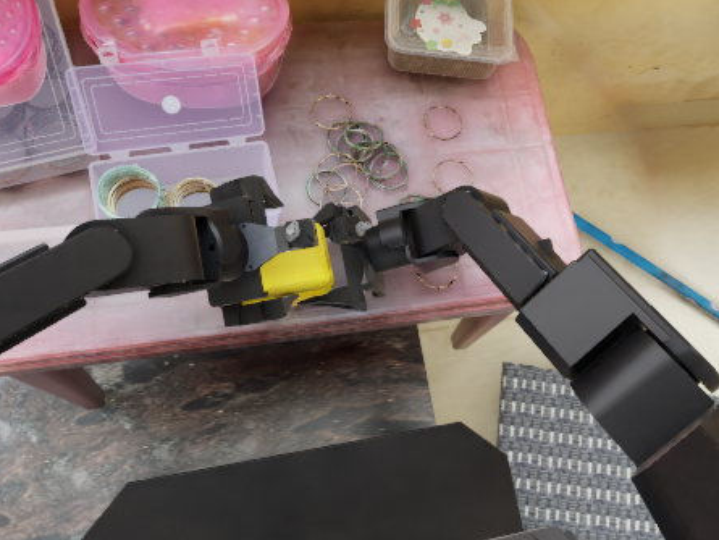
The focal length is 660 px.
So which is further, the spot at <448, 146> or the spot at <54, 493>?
Of the spot at <448, 146> and the spot at <54, 493>, the one farther from the camera is the spot at <54, 493>.

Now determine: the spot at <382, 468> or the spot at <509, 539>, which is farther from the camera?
Of the spot at <382, 468> and the spot at <509, 539>, the more remote from the camera is the spot at <382, 468>.

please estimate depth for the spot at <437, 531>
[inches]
Along the camera's viewing axis, the spot at <437, 531> is 37.2 inches out.

